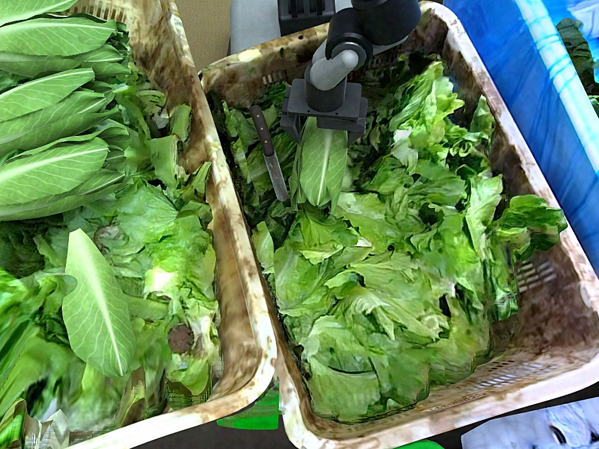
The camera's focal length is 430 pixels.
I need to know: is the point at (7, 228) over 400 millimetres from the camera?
Yes
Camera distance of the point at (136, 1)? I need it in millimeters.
718 millimetres
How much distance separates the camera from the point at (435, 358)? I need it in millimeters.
680 millimetres
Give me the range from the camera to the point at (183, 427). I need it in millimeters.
400 millimetres
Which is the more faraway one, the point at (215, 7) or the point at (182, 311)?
The point at (215, 7)
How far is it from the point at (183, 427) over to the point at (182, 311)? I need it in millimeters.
190 millimetres
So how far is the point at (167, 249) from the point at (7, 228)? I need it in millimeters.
191 millimetres
